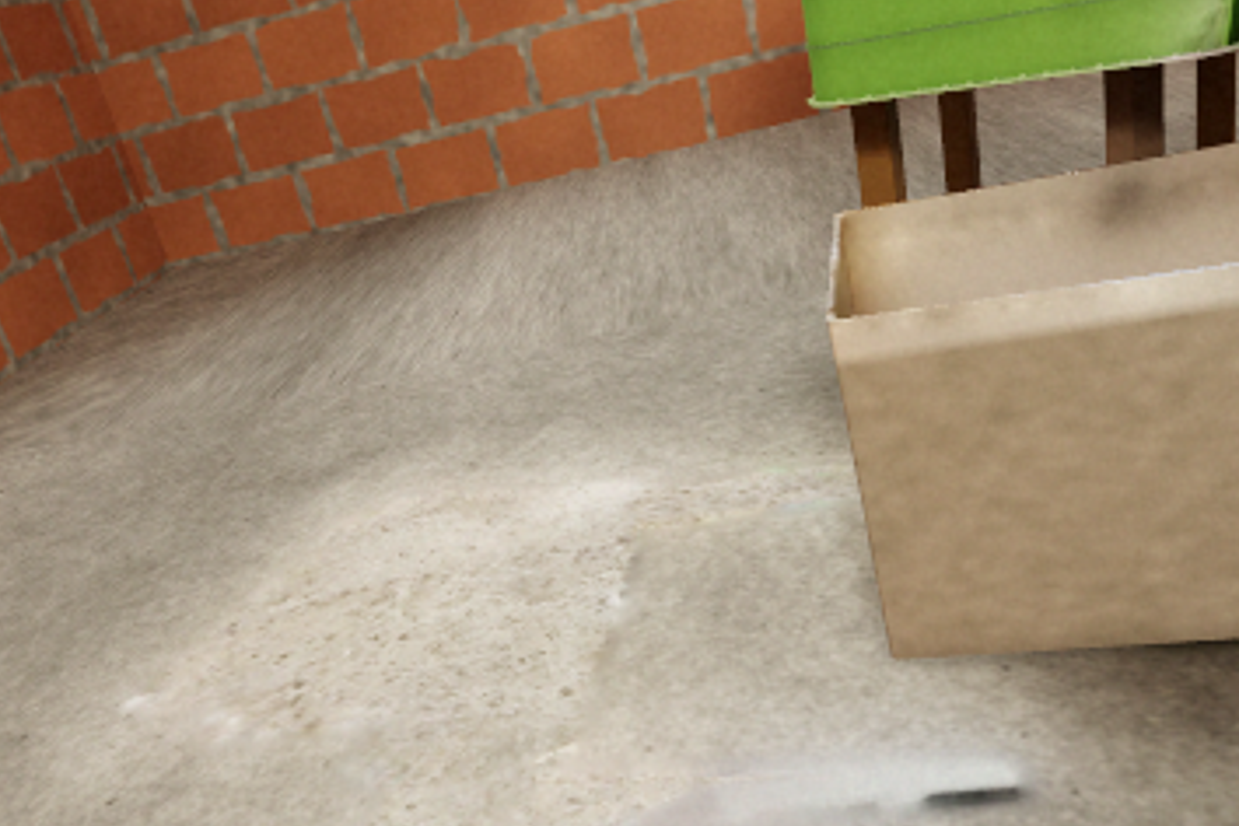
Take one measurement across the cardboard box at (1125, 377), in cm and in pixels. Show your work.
Actual size ≈ 35.9 cm
Edge pixels: (1112, 164), (1142, 643)
Size in pixels = √((1142 - 1112)² + (643 - 164)²) = 480 px
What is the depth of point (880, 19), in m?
0.866
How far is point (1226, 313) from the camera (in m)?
0.583
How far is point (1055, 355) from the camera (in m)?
0.616
